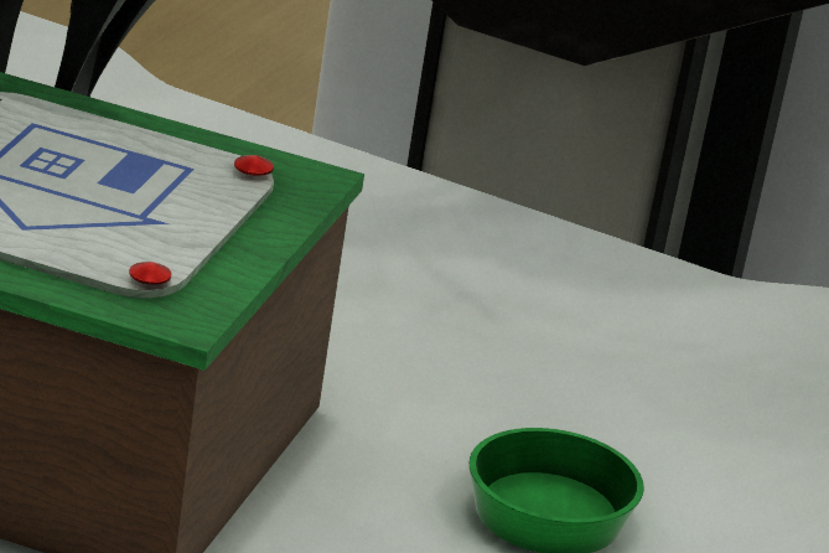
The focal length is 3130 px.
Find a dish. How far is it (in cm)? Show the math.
Pixel: (544, 508)
Opposite edges: (469, 470), (633, 511)
Size in the image = √((633 − 469)² + (511 − 470)²) = 169 px
Actual size ≈ 6.8 cm
Distance = focal length × actual size ÷ size in the image = 3130 × 6.8 ÷ 169 = 125.9 cm
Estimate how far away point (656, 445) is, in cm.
134.3
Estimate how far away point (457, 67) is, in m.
1.87
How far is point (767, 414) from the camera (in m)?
1.38
